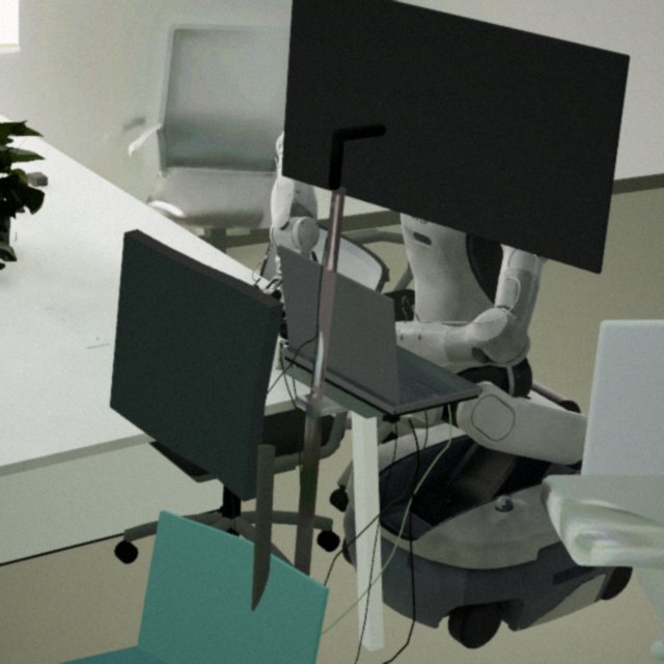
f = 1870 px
Give the range difference of the potted plant near (18, 190) relative to the laptop near (389, 384). Give it in metres. Digits only. 1.11
Let me know the depth of the spot at pixel (8, 462). Give it in metres. Digits only. 3.84
What is the direct line distance between the laptop near (389, 384) and the potted plant near (18, 190)? Give it in metres. Digits only. 1.53
